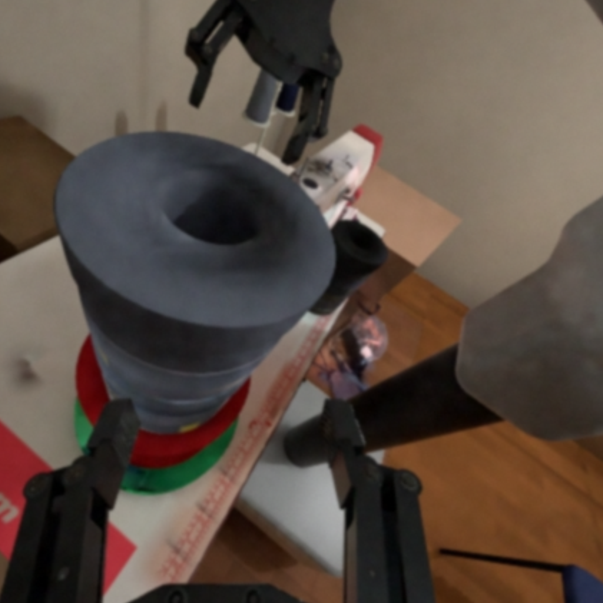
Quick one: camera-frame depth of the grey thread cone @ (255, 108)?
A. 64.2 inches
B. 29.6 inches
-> B
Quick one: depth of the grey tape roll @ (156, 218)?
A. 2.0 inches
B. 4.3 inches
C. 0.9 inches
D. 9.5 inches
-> B
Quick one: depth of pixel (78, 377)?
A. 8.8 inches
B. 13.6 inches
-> A
